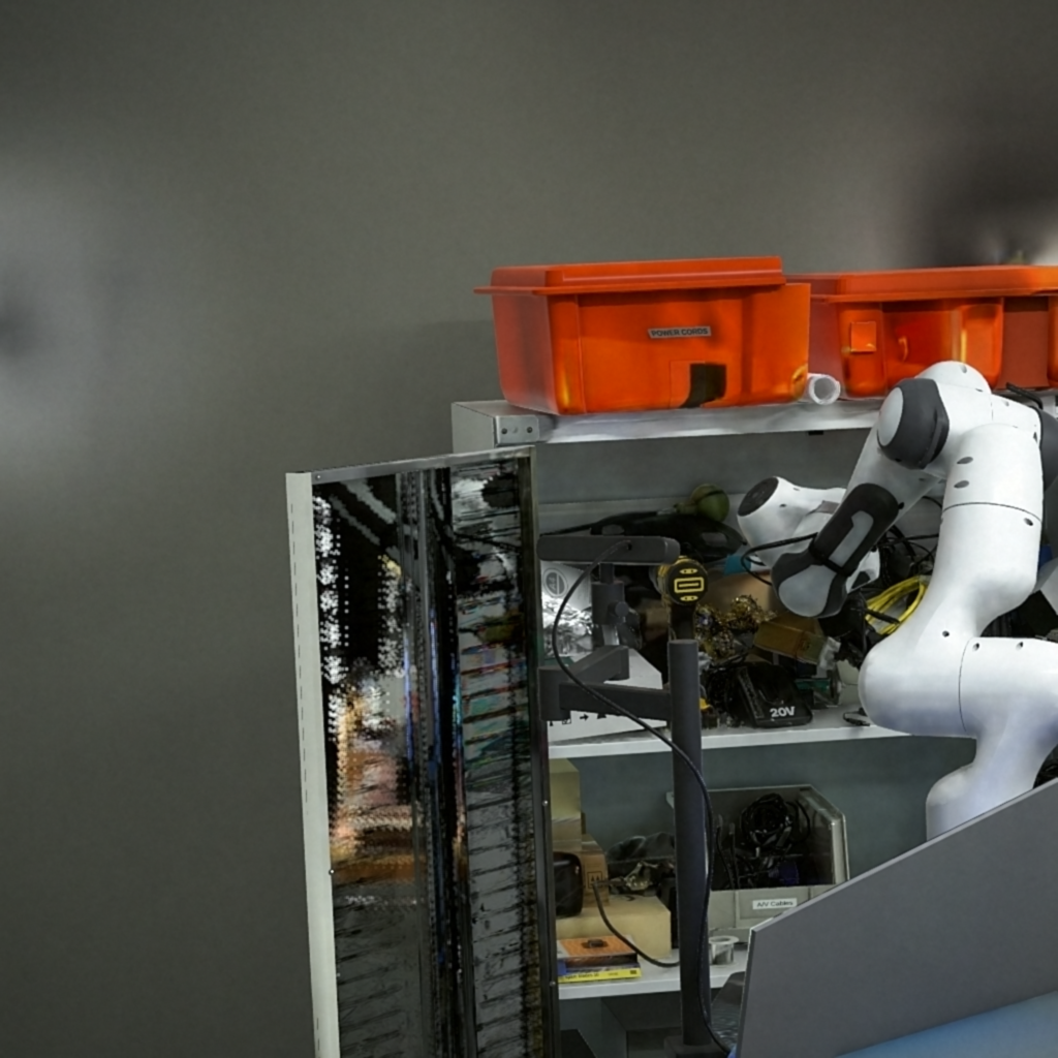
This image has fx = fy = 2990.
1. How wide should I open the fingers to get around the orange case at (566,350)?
0.2 m.
